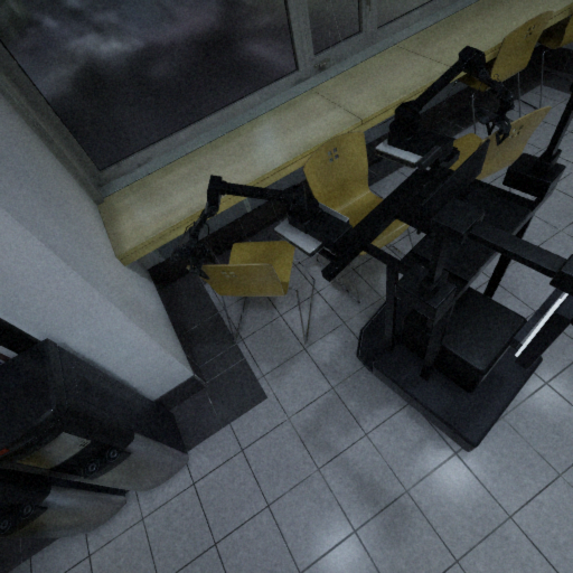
The wooden chair near [266, 265] has a depth from the camera of 1.55m.
By my estimate, the dark boxy machine near [84, 404] is 1.27m from the camera.
From the lens, the spot at [180, 207] is about 2.03m away.
By my estimate, the spot at [119, 553] is 1.74m from the camera.
Between the spot at [57, 548] and the spot at [280, 116], the object deeper in the scene is the spot at [280, 116].
Between the spot at [437, 73] and the spot at [95, 244], the one more in the foreground is the spot at [95, 244].
